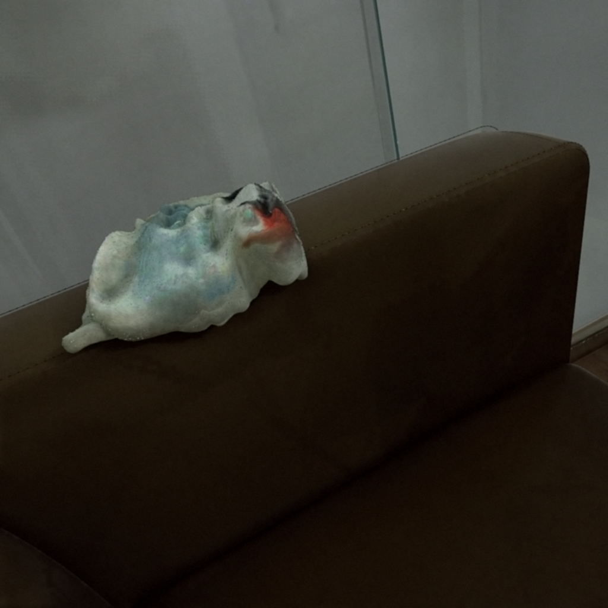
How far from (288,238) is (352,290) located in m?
0.104

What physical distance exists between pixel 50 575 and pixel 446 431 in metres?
0.359

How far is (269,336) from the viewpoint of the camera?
0.354 metres

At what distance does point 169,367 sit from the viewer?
33.2cm

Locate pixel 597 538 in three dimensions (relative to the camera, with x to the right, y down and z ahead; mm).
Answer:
(219, 175, 354)

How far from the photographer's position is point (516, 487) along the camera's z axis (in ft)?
1.321

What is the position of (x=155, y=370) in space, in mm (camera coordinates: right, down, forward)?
(-103, 46, 328)

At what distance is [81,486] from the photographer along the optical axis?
347mm

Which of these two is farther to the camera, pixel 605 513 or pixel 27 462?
pixel 605 513

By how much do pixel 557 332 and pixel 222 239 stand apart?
15.17 inches

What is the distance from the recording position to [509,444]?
1.451 feet

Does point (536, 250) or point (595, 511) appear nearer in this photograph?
point (595, 511)

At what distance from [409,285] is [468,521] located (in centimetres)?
19.9

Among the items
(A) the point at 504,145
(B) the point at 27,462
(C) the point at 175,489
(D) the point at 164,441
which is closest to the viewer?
(B) the point at 27,462

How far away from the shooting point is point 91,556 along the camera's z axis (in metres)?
0.381

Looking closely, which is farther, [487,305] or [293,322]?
[487,305]

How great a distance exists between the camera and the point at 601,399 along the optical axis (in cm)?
46.4

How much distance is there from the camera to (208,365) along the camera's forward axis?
0.343 metres

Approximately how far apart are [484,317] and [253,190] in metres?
0.259

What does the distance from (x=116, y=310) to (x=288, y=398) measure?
166 millimetres

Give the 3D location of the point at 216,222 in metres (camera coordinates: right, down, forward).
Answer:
(-0.055, -0.051, 0.297)

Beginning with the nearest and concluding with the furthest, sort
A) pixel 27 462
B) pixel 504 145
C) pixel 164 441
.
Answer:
1. pixel 27 462
2. pixel 164 441
3. pixel 504 145

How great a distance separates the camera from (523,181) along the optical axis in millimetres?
386
